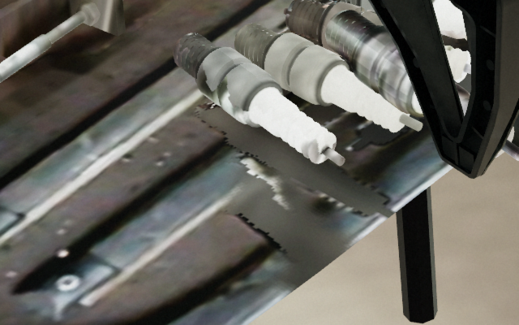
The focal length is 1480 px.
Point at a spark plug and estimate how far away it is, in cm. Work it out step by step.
Position in the image: (257, 104)
Endpoints: (244, 124), (275, 80)
Span in the image = √((275 − 244)² + (124 − 80)²) = 54 px
Actual span ≈ 1.7 cm
Depth = focal length × actual span / span in the image = 1480 × 1.7 / 54 = 46.6 cm
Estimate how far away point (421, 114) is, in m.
0.414
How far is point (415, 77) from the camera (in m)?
0.390
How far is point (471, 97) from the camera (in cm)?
37.0
